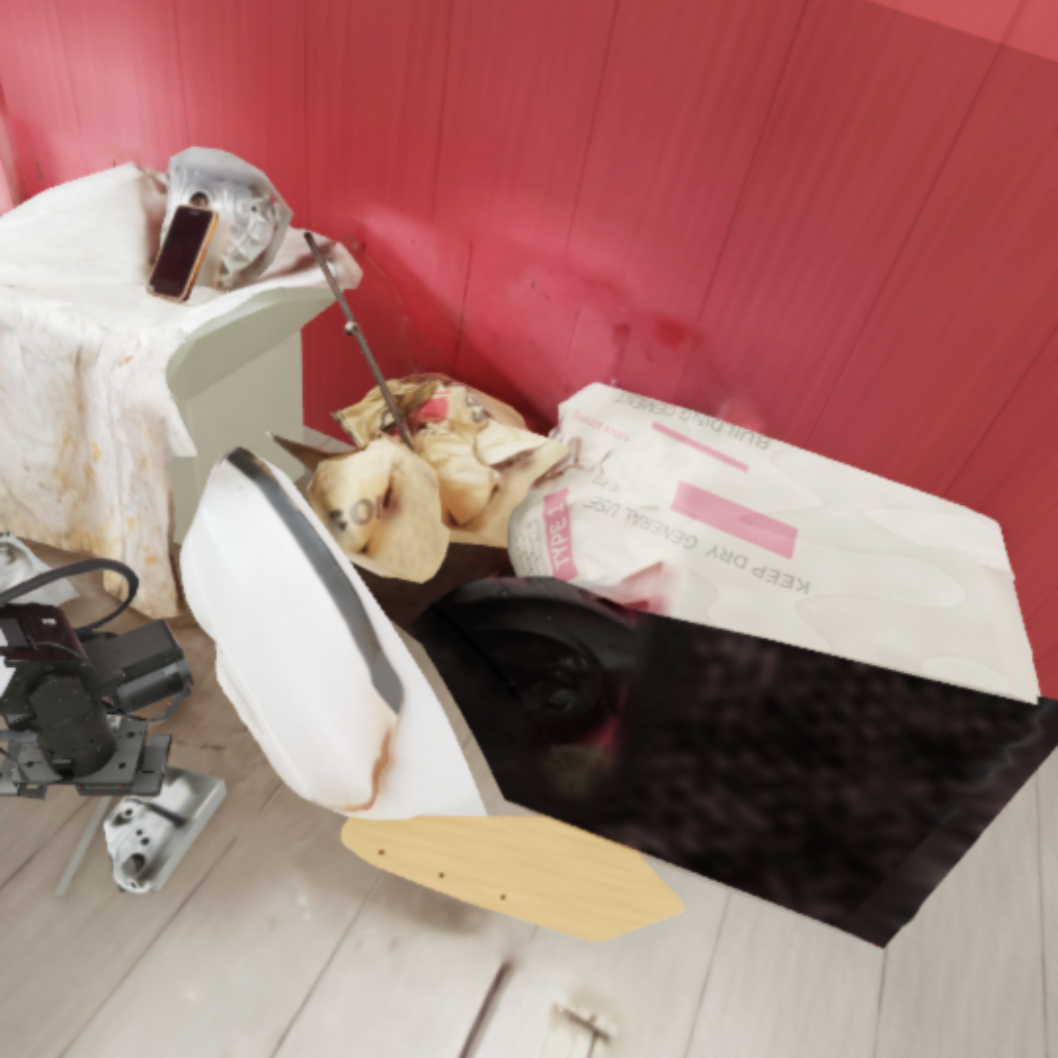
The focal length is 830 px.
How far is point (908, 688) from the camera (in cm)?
107.6
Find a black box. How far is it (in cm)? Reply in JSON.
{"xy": [820, 772], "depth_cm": 98.6}
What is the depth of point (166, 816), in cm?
96.4
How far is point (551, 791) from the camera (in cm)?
93.5
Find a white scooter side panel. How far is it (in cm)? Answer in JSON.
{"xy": [256, 528], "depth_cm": 93.1}
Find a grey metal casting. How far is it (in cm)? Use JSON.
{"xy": [159, 824], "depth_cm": 95.5}
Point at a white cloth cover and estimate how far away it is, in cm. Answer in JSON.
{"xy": [38, 410], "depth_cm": 105.1}
